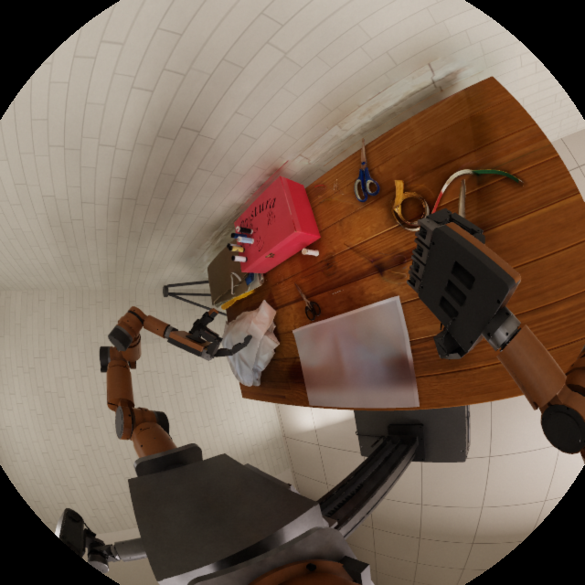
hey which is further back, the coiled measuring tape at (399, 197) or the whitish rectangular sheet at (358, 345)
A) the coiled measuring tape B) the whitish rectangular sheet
B
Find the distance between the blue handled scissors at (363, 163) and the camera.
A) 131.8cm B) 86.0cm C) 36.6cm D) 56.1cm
D
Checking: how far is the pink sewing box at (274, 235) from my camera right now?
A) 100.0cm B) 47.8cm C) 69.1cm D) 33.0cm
C
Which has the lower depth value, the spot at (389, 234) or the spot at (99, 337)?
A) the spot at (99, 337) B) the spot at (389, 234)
B
